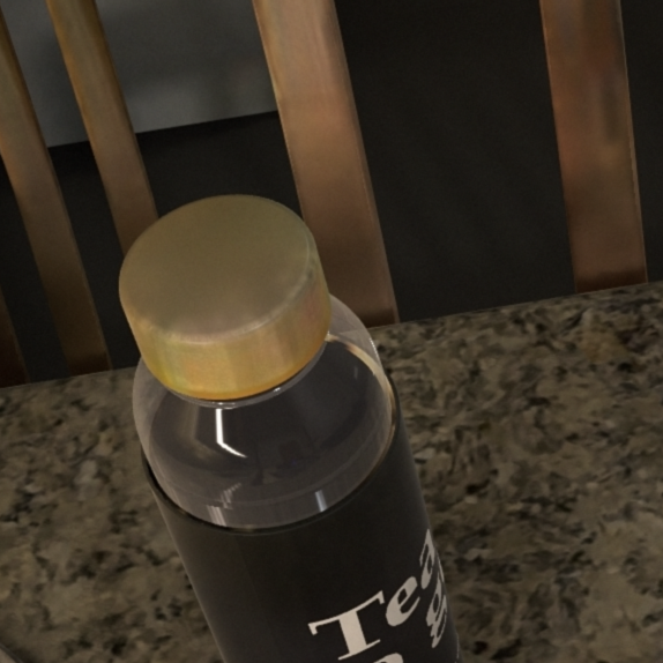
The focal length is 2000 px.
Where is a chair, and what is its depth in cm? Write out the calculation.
Location: (603, 190)
Endpoints: (558, 147), (634, 137)
Size in pixels = sqrt((634 - 558)^2 + (147 - 137)^2) = 77 px
Real size: about 3.7 cm
Distance = focal length * real size / size in pixels = 2000 * 3.7 / 77 = 96.1 cm
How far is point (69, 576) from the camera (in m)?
0.726
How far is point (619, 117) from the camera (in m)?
0.934
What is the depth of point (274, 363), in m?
0.488
